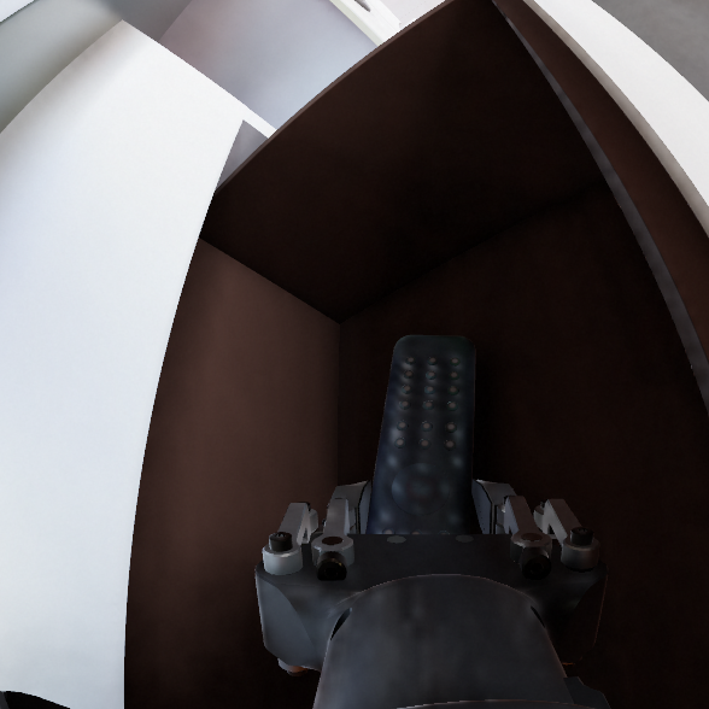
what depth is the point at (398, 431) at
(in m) Depth: 0.236 metres.
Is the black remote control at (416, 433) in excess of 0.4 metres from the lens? no
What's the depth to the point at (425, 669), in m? 0.057 metres, roughly.
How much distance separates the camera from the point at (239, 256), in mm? About 351 millimetres from the camera.
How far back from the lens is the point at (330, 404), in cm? Looks like 36.7 centimetres.
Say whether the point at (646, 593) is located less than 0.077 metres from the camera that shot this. no
